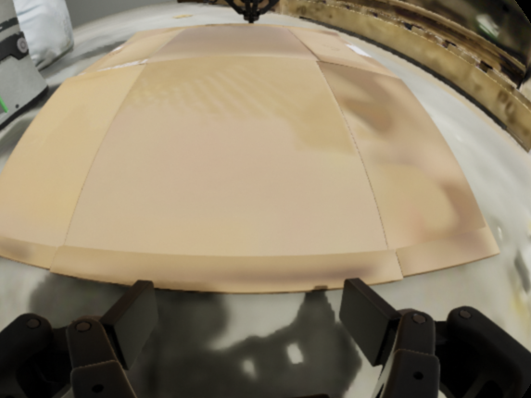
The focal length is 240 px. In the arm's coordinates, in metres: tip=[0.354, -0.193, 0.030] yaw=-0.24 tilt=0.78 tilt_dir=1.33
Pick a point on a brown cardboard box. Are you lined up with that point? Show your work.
Brown cardboard box: pixel (252, 164)
Where the gripper would land, going straight down: (248, 291)
Offset right in the image ≈ 0.004 m
Offset up in the image ≈ 0.082 m
Image right, in the arm's axes = (cos(yaw), sin(yaw)) = (cos(-0.24), sin(-0.24)) = (0.971, -0.238)
Image up, in the arm's axes = (-sin(yaw), cos(yaw)) = (0.238, 0.971)
Move = offset right × image right + offset up × image up = 0.004 × (0.971, -0.238) + 0.082 × (0.238, 0.971) = (0.023, 0.079) m
Target = tip + move = (0.354, -0.193) + (0.023, 0.079) = (0.377, -0.114) m
Distance to move = √(0.023² + 0.079²) = 0.082 m
Lined up (within 0.02 m)? 0.082 ≥ 0.02, so no
